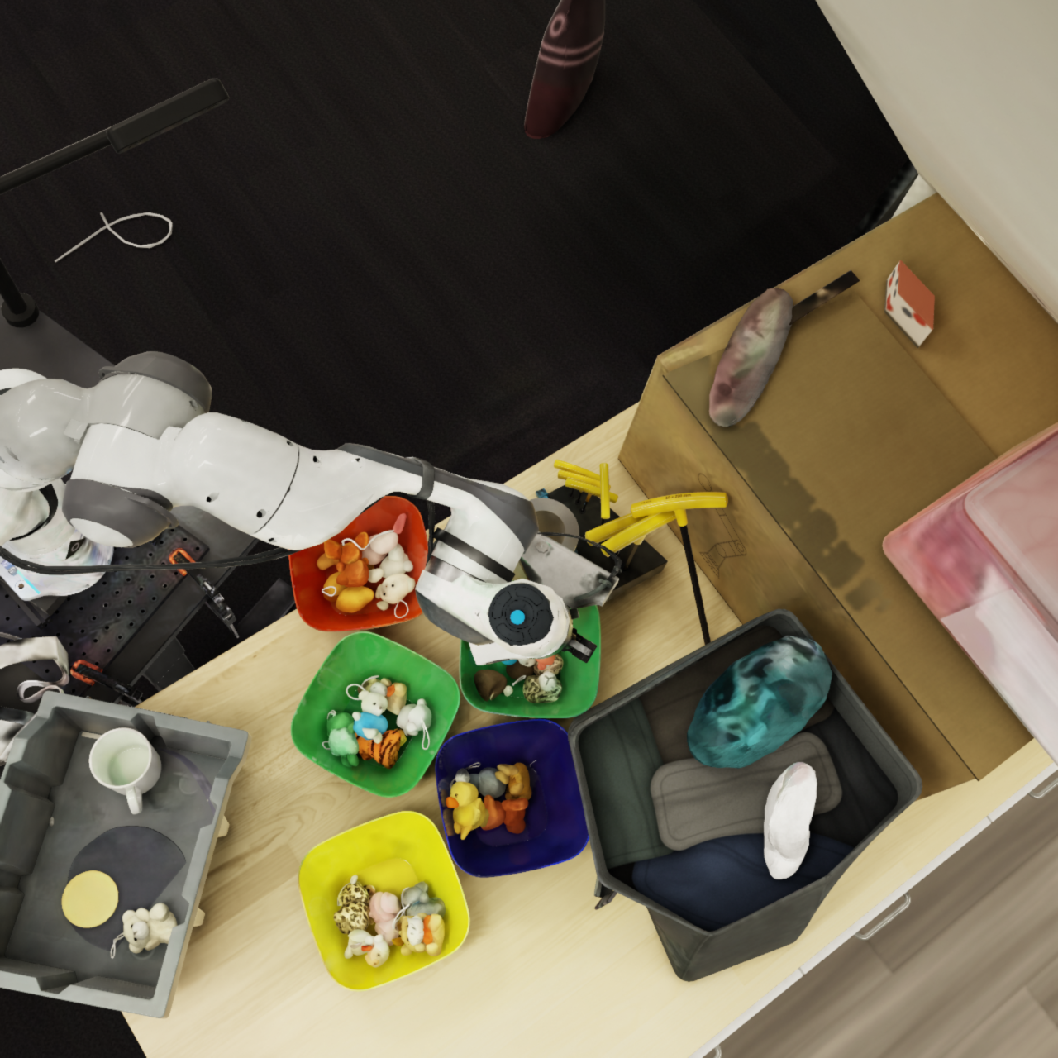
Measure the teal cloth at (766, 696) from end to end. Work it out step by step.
True size ≈ 20.1 cm
Edge pixels: (693, 756), (823, 651)
Size in the image = sqrt((823 - 693)^2 + (756 - 651)^2) = 167 px
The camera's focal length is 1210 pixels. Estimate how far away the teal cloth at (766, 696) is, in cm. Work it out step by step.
Depth = focal length * true size / size in the image = 1210 * 20.1 / 167 = 145.6 cm
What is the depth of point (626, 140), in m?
3.224
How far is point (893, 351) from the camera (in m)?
1.635
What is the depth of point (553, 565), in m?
1.509
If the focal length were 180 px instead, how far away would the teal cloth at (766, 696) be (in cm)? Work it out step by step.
Depth = focal length * true size / size in the image = 180 * 20.1 / 167 = 21.7 cm
